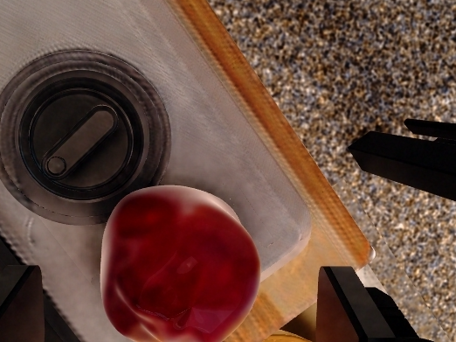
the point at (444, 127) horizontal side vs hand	right
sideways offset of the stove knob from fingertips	3 centimeters left
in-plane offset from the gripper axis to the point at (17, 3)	4 centimeters left and 7 centimeters up
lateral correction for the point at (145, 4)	left
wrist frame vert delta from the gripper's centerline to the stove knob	3 centimeters up
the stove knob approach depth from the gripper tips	2 centimeters
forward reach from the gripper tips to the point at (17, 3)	4 centimeters
